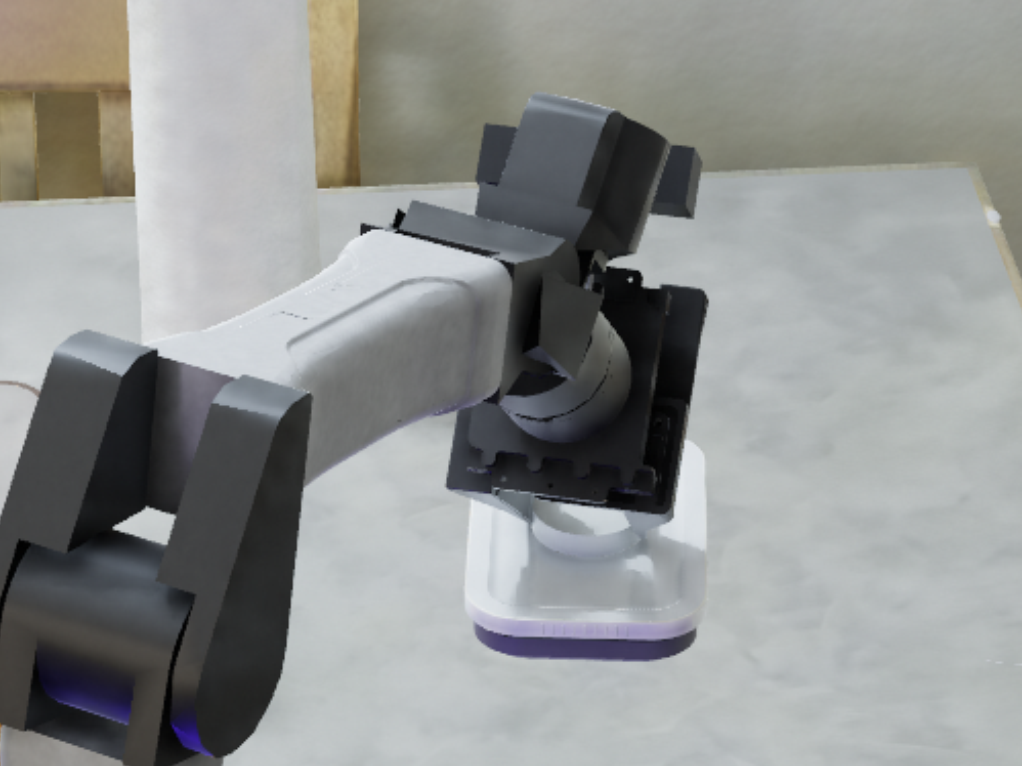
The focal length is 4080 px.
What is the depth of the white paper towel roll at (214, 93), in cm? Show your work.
Real span ~ 9.7 cm
Edge pixels: (131, 97), (310, 89)
Span in the image = sqrt((310 - 131)**2 + (97 - 89)**2) = 179 px
Depth = focal length * real span / span in the image = 4080 * 9.7 / 179 = 221.1 cm
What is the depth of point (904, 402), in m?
2.219
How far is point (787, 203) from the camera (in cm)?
240.2
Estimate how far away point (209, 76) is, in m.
2.155
